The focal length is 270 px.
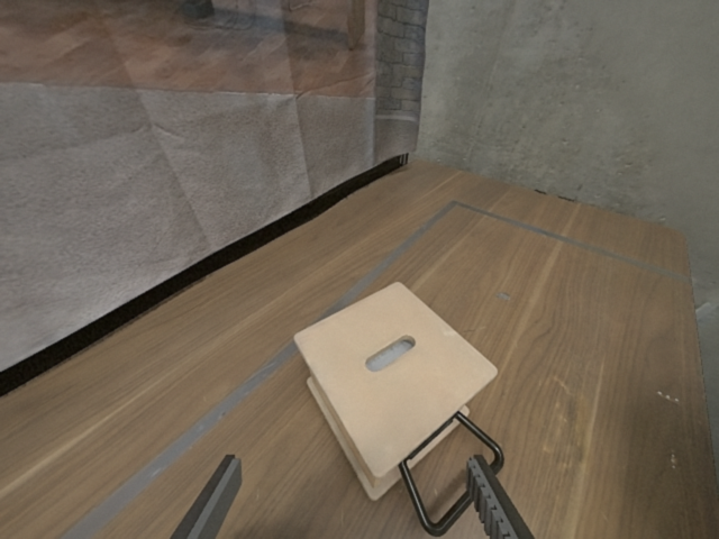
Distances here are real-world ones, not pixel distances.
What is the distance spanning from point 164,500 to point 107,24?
485 millimetres

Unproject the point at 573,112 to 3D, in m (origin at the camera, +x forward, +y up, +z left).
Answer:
(0.662, 0.388, -0.530)

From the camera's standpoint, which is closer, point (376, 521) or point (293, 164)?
point (376, 521)

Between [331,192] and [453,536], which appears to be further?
[331,192]

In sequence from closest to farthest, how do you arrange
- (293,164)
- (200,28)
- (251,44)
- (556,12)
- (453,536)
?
1. (453,536)
2. (200,28)
3. (251,44)
4. (293,164)
5. (556,12)

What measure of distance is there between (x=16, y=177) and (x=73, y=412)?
0.275m

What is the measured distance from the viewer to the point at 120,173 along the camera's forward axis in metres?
0.325

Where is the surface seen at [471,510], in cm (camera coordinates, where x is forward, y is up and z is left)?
(26.5, -23.9, -11.1)

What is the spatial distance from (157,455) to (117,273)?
0.238 metres

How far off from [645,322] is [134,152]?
31.00 inches

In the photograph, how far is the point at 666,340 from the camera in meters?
0.413

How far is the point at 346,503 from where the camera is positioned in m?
0.268

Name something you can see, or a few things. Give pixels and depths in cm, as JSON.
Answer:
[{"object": "drawer", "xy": [406, 473], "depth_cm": 23.9}, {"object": "wooden box", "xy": [365, 420], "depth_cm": 22.3}]

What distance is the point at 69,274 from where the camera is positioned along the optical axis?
1.068 ft

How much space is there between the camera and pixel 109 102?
0.964ft

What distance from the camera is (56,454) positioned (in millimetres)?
297

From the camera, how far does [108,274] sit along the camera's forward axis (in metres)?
0.358

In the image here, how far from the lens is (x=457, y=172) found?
0.890m
